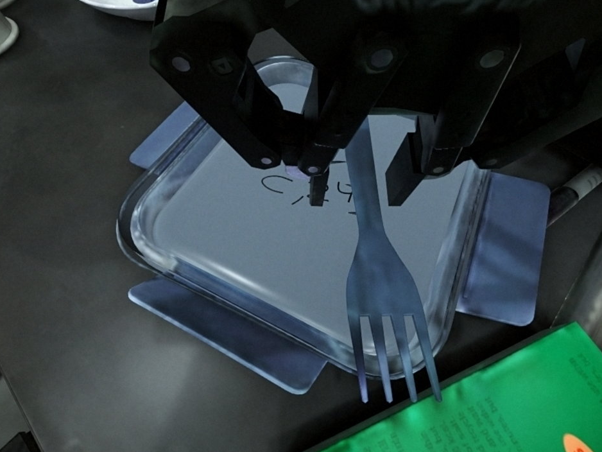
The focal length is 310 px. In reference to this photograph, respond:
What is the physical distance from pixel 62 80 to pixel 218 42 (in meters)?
0.240

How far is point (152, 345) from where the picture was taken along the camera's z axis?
0.459 ft

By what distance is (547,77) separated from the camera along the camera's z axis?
0.104m

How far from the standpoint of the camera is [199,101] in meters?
0.087

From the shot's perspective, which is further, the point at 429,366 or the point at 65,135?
the point at 65,135

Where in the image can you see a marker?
(588, 174)

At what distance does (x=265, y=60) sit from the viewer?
0.213 metres

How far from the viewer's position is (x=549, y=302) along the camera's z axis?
0.485 feet

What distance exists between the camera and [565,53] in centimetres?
9.5

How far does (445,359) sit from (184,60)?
0.486ft

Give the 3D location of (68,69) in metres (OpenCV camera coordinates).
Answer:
(-0.183, -0.124, 0.241)

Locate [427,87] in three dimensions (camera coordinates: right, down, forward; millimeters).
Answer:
(35, -39, 86)

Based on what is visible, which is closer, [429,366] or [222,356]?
[429,366]

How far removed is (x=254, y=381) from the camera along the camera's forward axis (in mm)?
132

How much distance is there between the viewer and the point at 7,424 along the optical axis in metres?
0.857

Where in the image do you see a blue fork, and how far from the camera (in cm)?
(387, 293), 13.0 cm

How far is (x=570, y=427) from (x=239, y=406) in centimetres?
11.9

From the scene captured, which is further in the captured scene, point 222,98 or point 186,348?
point 186,348
